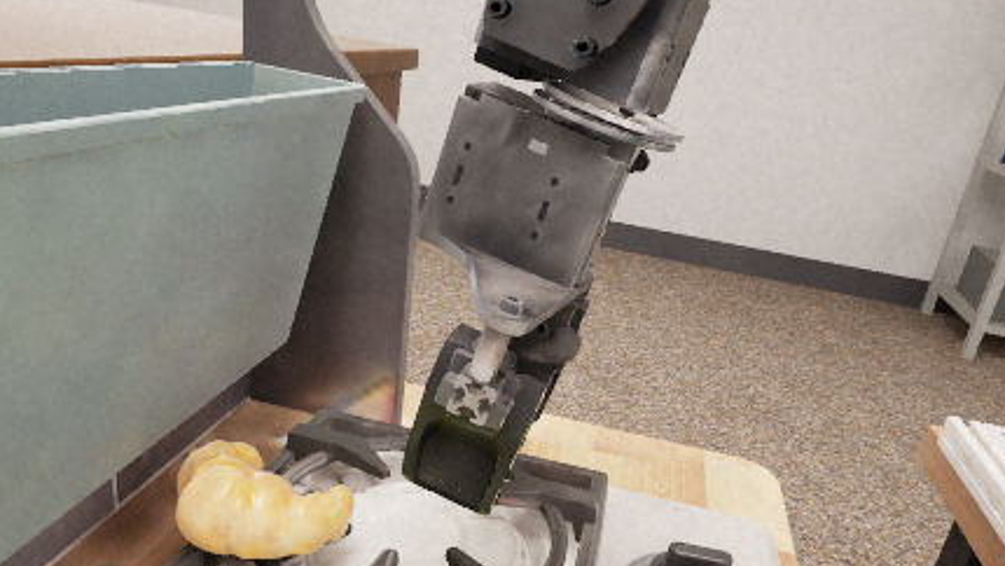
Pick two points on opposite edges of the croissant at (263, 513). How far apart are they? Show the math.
True span ≈ 5.6 cm
Edges: (178, 476), (326, 540)
Span in the image = √((326 - 178)² + (540 - 476)²) = 161 px
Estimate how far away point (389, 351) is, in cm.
37.0
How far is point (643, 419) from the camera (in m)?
1.591
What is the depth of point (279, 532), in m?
0.239
